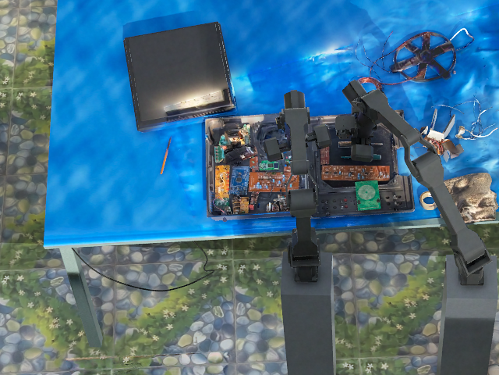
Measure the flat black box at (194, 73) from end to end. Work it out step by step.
Physical span ~ 30.6 cm
Endpoints: (130, 85), (229, 68)
Span in the image = sqrt((229 - 130)**2 + (85 - 68)**2) = 100 px
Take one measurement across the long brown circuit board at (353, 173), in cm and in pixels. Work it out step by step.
Physical span ~ 19.9 cm
Endpoints: (321, 173), (389, 173)
Span in the image = 389 - 321 = 68 px
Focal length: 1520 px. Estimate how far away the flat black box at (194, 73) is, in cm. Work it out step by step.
Depth = focal length * physical span / span in the image = 1520 * 30.6 / 100 = 465.1 cm
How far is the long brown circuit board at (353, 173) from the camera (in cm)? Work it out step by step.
Depth = focal length * physical span / span in the image = 1520 * 19.9 / 68 = 444.8 cm
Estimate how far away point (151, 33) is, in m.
4.76
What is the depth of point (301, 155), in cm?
397.6
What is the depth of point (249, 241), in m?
5.17
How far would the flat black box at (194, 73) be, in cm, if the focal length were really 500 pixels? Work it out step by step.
Depth = focal length * physical span / span in the image = 500 * 30.6 / 100 = 153.0 cm
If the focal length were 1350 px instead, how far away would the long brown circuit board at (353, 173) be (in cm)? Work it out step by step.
Depth = focal length * physical span / span in the image = 1350 * 19.9 / 68 = 395.1 cm
